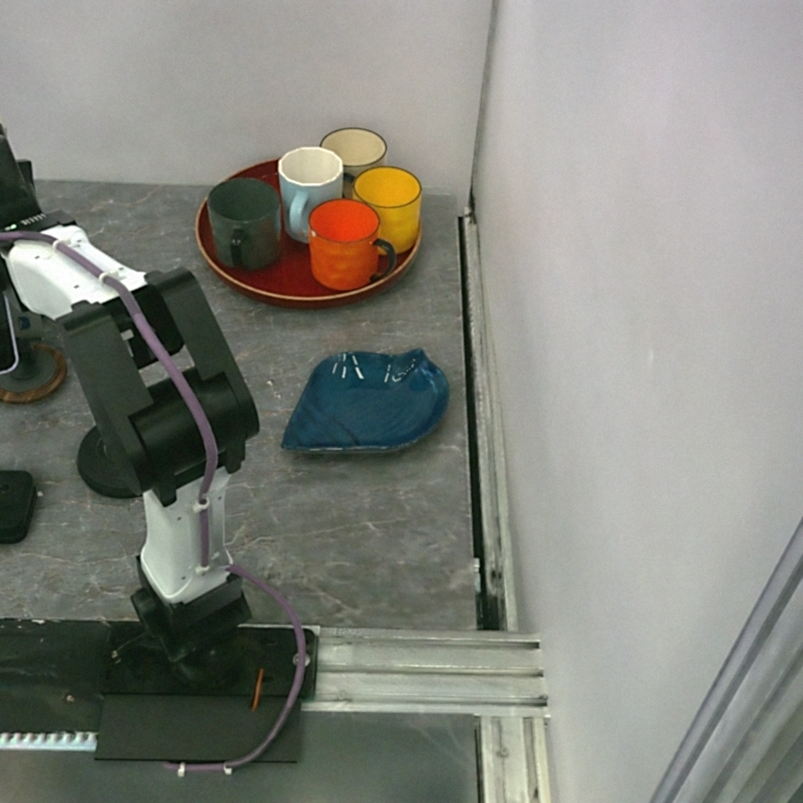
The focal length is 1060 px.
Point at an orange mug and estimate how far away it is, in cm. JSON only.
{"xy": [344, 236], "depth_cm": 139.4}
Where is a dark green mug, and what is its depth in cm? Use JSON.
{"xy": [250, 241], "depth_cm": 133.6}
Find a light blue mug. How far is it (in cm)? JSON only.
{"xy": [303, 170], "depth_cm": 140.1}
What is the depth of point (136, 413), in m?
0.679
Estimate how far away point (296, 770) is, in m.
0.941
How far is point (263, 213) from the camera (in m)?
1.403
